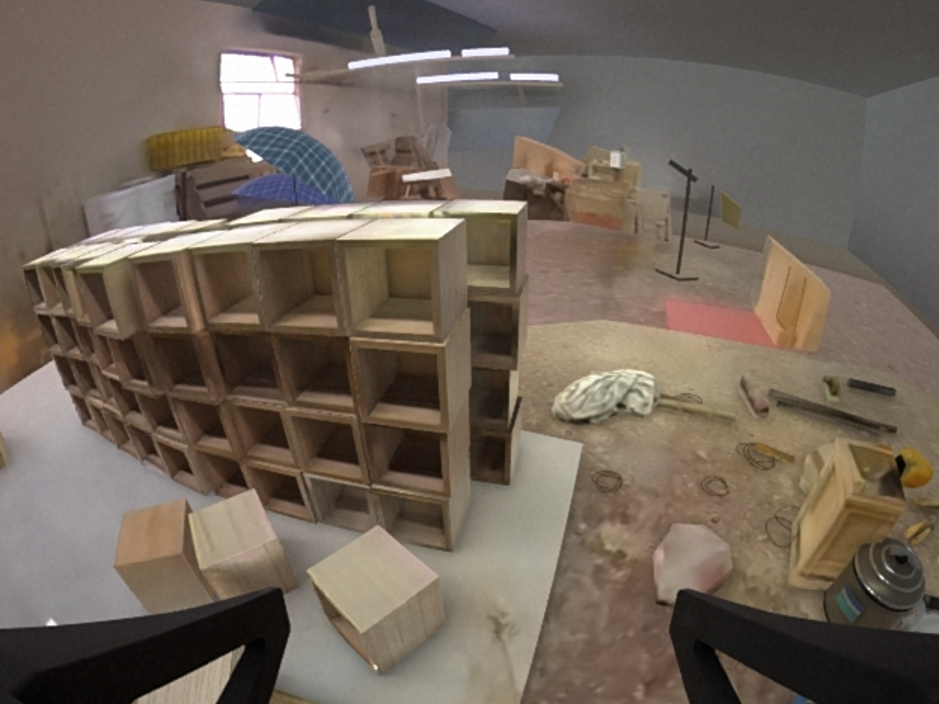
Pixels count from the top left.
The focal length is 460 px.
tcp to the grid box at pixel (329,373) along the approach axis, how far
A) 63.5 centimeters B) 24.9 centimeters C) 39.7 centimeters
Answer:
C) 39.7 centimeters
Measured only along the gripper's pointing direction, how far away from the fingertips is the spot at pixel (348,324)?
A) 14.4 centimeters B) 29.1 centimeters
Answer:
B) 29.1 centimeters
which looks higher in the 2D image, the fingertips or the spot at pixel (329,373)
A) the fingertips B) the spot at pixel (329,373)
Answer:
B) the spot at pixel (329,373)
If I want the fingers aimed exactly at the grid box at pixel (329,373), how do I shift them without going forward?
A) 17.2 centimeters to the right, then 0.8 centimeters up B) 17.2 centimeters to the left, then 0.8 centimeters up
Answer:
B) 17.2 centimeters to the left, then 0.8 centimeters up
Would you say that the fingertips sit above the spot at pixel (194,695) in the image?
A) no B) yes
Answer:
B) yes
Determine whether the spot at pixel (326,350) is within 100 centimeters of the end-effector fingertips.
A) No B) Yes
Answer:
B) Yes
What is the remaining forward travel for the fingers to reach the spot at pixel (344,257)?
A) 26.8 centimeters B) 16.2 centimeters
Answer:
A) 26.8 centimeters
